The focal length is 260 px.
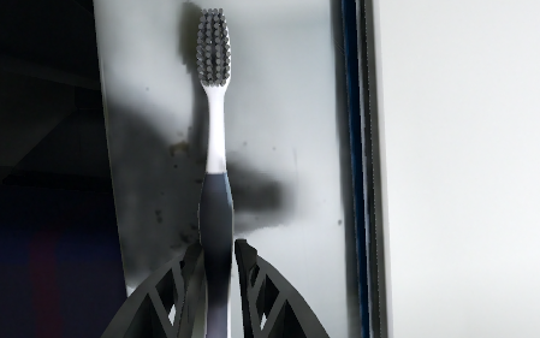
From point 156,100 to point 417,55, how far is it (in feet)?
0.408

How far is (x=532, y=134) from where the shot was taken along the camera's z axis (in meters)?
0.134

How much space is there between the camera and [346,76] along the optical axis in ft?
0.479

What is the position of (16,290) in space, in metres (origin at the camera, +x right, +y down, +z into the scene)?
(-0.390, 0.186, 0.354)

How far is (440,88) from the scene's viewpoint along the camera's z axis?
124 millimetres

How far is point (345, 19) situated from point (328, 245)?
12.5 cm

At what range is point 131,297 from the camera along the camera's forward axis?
3.12 inches

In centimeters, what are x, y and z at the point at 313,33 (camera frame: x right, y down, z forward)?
(2.1, -7.4, 14.0)

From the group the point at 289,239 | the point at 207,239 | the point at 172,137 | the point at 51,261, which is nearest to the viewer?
the point at 207,239

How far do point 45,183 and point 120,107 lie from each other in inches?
33.01

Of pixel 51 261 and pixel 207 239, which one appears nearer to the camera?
pixel 207 239

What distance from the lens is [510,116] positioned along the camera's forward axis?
13.1cm

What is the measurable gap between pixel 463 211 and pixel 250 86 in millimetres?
114

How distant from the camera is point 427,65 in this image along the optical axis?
4.75 inches

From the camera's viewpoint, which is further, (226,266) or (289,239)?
(289,239)

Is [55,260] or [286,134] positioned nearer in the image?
[286,134]

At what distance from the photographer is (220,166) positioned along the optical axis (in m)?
0.111

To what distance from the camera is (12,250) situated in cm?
34.4

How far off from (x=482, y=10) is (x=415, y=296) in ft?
0.418

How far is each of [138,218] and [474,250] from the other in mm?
166

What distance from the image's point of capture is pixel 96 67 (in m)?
0.418

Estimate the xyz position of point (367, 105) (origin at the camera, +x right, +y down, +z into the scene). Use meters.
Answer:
(0.046, -0.033, 0.139)

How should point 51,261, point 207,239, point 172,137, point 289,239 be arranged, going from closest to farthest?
point 207,239, point 172,137, point 289,239, point 51,261
